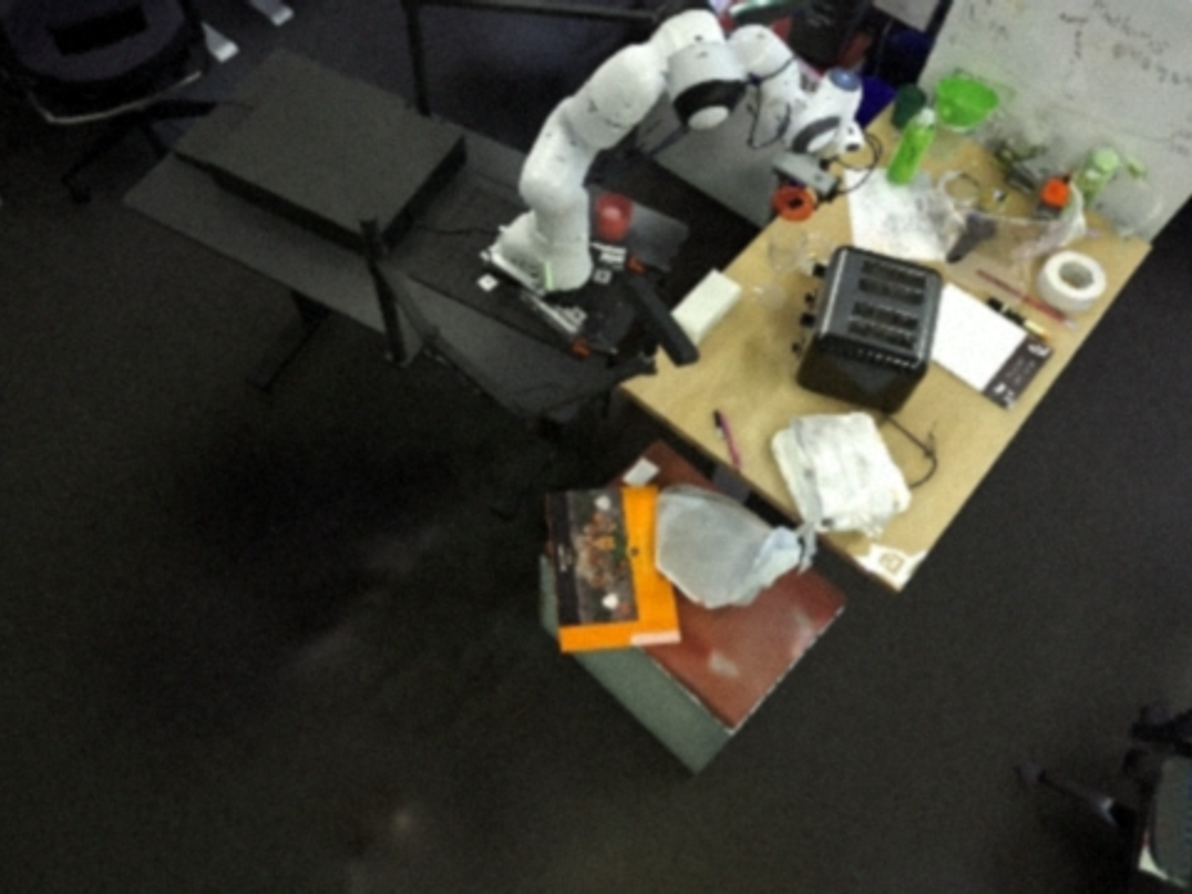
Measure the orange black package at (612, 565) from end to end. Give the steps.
Real size ~ 35.5 cm
Opposite edges: (605, 489), (620, 648)
Size in the image = sqrt((620 - 605)**2 + (648 - 489)**2) = 160 px
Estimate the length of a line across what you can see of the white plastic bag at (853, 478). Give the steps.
Real size ~ 24.2 cm
Opposite edges: (834, 415), (869, 526)
Size in the image = sqrt((869 - 834)**2 + (526 - 415)**2) = 116 px
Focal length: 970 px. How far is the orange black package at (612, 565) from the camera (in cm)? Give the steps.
Distance = focal length * real size / size in the image = 970 * 35.5 / 160 = 215.2 cm
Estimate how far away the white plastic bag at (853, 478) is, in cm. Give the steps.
Distance = focal length * real size / size in the image = 970 * 24.2 / 116 = 202.4 cm
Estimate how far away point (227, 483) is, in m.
2.780
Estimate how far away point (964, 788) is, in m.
2.457
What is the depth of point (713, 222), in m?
3.294
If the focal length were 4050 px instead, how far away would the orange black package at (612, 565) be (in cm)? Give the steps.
Distance = focal length * real size / size in the image = 4050 * 35.5 / 160 = 898.6 cm
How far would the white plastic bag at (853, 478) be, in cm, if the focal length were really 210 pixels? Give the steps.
Distance = focal length * real size / size in the image = 210 * 24.2 / 116 = 43.8 cm
